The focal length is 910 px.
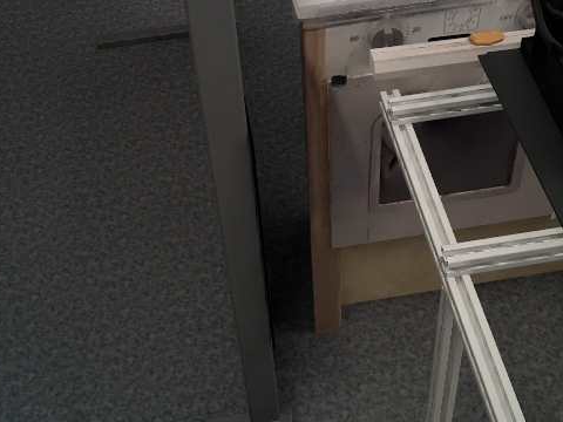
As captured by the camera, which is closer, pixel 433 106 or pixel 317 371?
pixel 433 106

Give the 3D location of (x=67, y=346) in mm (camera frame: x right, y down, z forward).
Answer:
(-352, 223, 1494)

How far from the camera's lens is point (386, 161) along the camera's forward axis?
1.214 metres

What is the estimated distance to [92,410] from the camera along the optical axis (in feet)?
4.621

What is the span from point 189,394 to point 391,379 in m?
0.315

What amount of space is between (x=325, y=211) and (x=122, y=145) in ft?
2.237

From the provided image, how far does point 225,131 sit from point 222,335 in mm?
630

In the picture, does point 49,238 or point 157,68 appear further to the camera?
point 157,68

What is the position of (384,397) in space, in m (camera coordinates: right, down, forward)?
(0.157, 0.287, 1.395)

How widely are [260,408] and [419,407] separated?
0.245 meters

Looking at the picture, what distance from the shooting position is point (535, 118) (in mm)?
852

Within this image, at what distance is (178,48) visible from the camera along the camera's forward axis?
6.662 feet

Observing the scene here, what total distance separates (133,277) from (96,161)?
1.038ft

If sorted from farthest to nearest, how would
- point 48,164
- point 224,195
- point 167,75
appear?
1. point 167,75
2. point 48,164
3. point 224,195

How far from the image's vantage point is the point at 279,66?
77.44 inches

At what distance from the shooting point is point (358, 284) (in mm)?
1486

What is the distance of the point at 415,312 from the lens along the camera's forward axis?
150.1cm

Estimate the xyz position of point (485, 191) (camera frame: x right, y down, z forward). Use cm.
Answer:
(28.7, -2.7, 128.3)

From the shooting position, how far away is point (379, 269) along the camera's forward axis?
1465 millimetres

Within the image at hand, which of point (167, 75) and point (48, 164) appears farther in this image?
point (167, 75)

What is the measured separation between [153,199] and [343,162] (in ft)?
1.995

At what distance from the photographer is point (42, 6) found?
2.175 meters

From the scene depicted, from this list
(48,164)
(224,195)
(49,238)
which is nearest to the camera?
(224,195)
